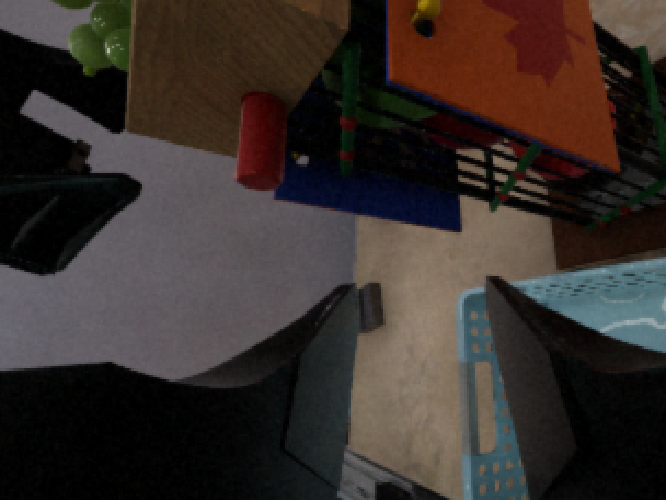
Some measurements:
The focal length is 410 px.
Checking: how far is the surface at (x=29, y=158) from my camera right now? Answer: 12.1 inches
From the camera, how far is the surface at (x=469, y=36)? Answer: 5.6 inches
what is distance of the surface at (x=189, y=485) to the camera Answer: 2.1 inches
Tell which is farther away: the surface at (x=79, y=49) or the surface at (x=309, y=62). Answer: the surface at (x=79, y=49)
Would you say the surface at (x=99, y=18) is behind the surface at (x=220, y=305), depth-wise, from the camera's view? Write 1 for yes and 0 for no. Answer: 0
